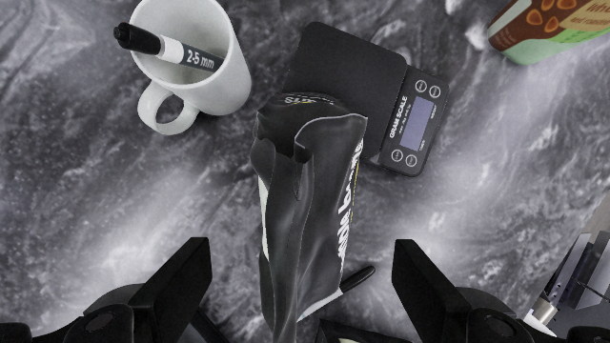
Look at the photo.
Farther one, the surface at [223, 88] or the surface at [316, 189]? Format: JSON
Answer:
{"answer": "surface at [223, 88]"}
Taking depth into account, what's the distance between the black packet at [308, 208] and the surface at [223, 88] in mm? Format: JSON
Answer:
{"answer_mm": 187}
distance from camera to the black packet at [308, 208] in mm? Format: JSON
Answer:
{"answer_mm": 58}
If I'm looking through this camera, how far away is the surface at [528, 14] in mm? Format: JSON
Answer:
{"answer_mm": 249}
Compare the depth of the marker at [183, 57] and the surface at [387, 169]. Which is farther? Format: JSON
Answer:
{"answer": "surface at [387, 169]"}
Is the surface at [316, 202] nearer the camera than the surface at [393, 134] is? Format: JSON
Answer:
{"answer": true}
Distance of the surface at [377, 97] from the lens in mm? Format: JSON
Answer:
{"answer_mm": 262}
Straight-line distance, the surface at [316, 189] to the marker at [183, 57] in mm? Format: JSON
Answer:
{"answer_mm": 178}
